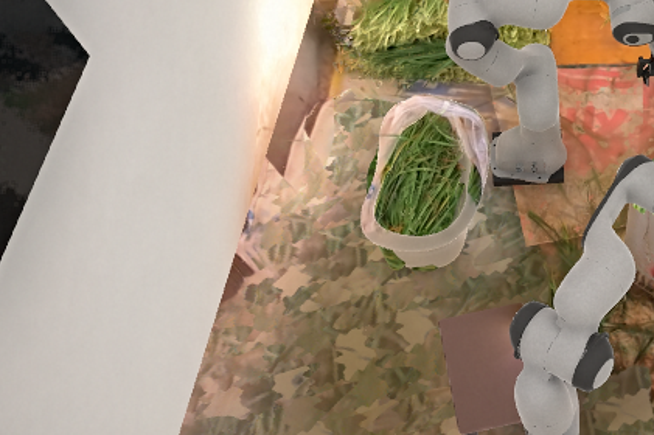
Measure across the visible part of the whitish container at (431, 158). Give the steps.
Physical size ≈ 45.9 cm
Edge pixels: (406, 267), (446, 99)
Size in pixels = √((446 − 406)² + (267 − 99)²) = 173 px
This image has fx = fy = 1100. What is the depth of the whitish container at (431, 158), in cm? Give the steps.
Distance = focal length × physical size / size in pixels = 1100 × 45.9 / 173 = 291.8 cm
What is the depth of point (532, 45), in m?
2.897
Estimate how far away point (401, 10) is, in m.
3.285
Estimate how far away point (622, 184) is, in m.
2.262
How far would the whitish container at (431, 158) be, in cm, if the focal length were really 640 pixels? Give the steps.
Distance = focal length × physical size / size in pixels = 640 × 45.9 / 173 = 169.8 cm
